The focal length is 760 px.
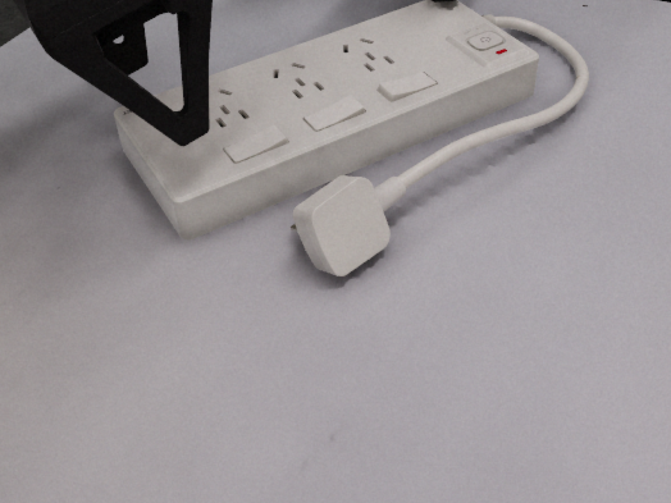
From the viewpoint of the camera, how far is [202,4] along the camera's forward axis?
28.7cm

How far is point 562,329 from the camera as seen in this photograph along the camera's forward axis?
0.314 metres

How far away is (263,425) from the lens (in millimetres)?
287

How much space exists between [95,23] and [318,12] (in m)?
0.259

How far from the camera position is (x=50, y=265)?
350 millimetres

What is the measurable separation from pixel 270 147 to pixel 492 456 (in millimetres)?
175

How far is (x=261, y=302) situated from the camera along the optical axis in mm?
330

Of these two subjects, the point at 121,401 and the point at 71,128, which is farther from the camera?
the point at 71,128

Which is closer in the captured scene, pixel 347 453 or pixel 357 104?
pixel 347 453

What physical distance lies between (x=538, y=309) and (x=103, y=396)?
0.181 m

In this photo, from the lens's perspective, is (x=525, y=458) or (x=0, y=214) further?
(x=0, y=214)

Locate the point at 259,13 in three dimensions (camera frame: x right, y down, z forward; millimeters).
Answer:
(-50, -157, 505)

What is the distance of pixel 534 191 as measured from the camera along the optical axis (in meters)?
0.373

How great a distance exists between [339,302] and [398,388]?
5.0 cm

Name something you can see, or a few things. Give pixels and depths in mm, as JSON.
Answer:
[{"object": "white power strip", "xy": [301, 136], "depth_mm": 370}]

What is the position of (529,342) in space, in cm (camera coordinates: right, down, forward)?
(7.9, 3.7, 31.0)

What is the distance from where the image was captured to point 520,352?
307 mm

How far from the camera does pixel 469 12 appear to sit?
1.460 feet
